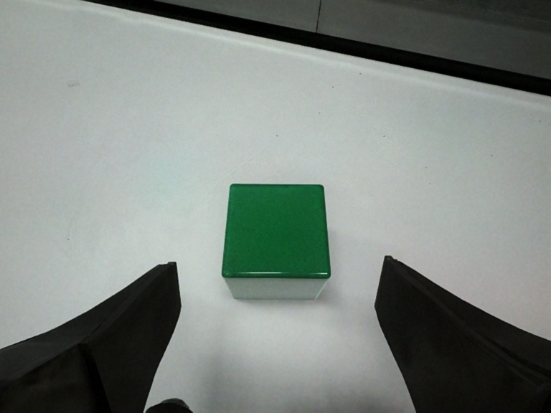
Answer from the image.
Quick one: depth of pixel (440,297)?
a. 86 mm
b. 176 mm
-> a. 86 mm
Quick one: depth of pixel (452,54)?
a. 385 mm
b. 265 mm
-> b. 265 mm
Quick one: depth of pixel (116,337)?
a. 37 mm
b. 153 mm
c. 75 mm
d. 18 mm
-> c. 75 mm
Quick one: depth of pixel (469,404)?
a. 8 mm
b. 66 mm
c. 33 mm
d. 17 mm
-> b. 66 mm
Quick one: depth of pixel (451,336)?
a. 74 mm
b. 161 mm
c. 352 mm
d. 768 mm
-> a. 74 mm
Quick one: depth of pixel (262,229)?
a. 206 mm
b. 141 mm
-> b. 141 mm
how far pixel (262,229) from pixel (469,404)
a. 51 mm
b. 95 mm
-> b. 95 mm
